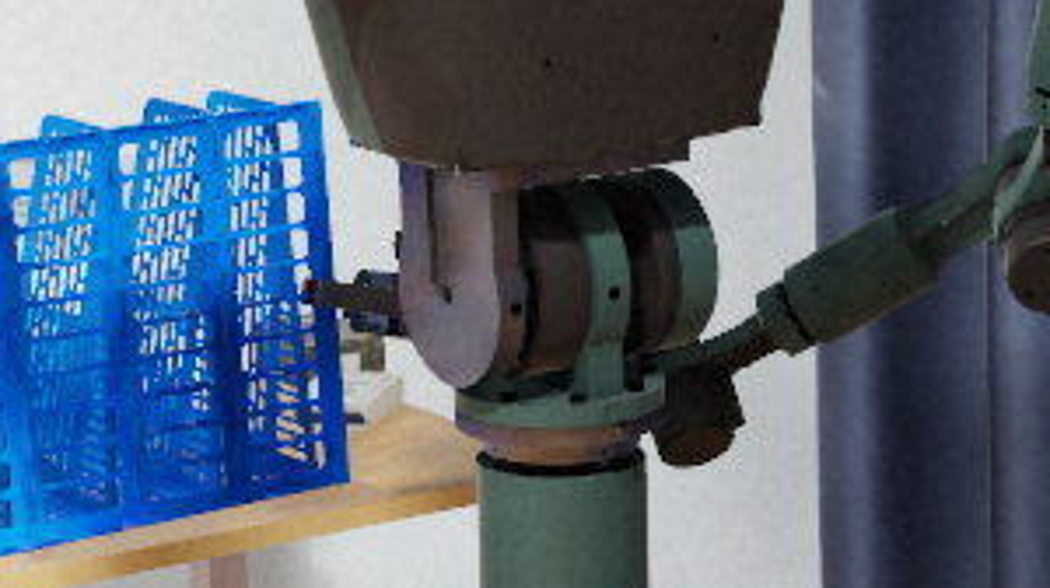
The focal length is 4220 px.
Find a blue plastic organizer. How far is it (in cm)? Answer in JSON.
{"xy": [334, 474], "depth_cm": 278.9}
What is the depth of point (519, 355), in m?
2.478
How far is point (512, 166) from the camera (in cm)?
234.9
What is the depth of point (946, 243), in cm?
279.2
